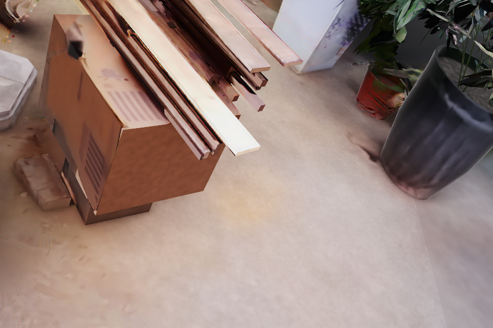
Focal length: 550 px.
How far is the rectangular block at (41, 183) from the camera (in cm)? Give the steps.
Actual size ≈ 17.6 cm
Edge pixels: (27, 157), (55, 209)
Size in pixels = √((55 - 27)² + (209 - 157)²) = 59 px
Depth = focal length · actual size / size in pixels = 550 · 17.6 / 59 = 164.1 cm
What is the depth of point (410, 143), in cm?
219.5
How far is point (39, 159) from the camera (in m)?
1.60
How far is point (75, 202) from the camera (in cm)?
159.2
